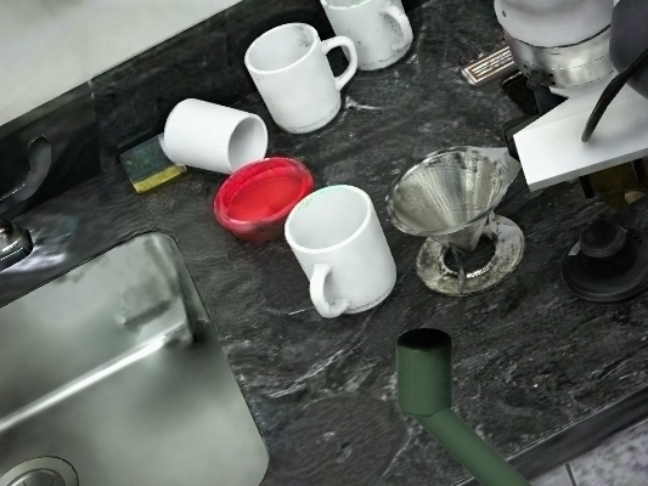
In this image, the depth of the spot at column 434, row 185 is roughly 3.8 feet.
In this image, the depth of the steel coffee dripper near column 467, row 197 is roughly 3.8 feet.
In this image, the depth of the black kettle lid near column 623, row 258 is roughly 3.6 feet.
In this image, the depth of the round red dish near column 243, row 210 is roughly 4.3 feet.
In this image, the depth of the spot at column 38, row 7 is roughly 4.4 feet.
In this image, the depth of the faucet lever near column 34, row 179 is roughly 4.5 feet.
The z-distance from the camera to the white mug near column 330, row 231 is 3.9 feet.
